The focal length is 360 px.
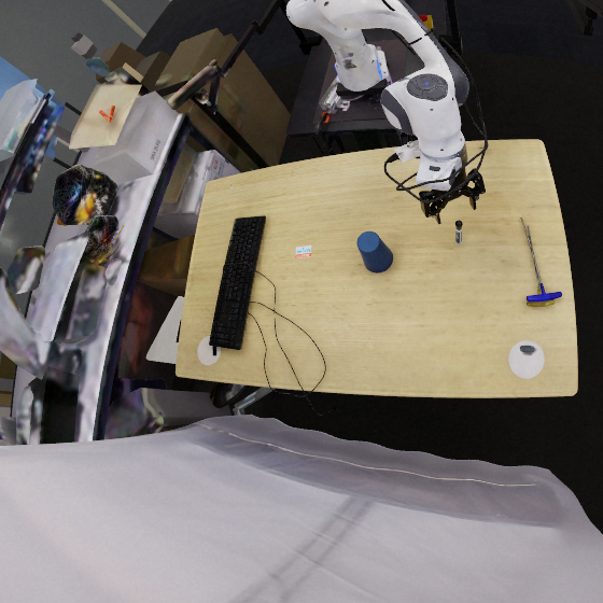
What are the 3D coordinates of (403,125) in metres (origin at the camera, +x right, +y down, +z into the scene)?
(0.180, -0.316, 0.566)

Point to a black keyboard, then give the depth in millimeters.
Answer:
[238, 262], 1142 millimeters

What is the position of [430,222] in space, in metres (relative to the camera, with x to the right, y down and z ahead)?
(0.360, -0.223, 0.938)

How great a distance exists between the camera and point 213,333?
43.82 inches

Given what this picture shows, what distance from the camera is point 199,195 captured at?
1.449 m

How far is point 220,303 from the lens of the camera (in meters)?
1.131

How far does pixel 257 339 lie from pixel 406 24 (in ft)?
2.969

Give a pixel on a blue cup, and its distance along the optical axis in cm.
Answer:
(379,252), 87.4 cm

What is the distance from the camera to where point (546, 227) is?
79.6 cm

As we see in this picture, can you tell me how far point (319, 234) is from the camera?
42.18 inches

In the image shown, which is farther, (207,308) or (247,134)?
(247,134)

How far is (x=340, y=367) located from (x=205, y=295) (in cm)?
54.2

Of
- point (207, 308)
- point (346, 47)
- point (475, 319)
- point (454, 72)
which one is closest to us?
point (454, 72)

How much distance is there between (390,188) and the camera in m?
1.013

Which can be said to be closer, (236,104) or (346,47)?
(346,47)

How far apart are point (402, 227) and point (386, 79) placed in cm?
54.9

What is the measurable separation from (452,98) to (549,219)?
1.814 feet

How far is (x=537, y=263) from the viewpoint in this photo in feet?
2.588

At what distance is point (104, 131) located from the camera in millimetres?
1191
